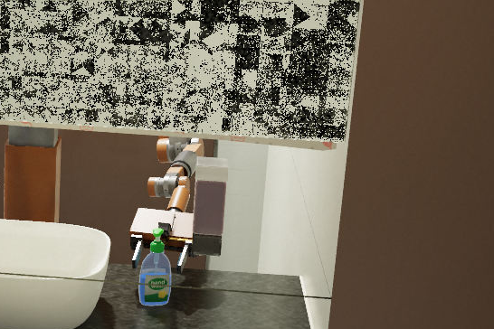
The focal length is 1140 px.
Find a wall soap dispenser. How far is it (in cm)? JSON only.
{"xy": [205, 221], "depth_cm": 206.5}
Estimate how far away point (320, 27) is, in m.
1.958
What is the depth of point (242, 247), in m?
4.275
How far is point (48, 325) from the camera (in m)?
2.220
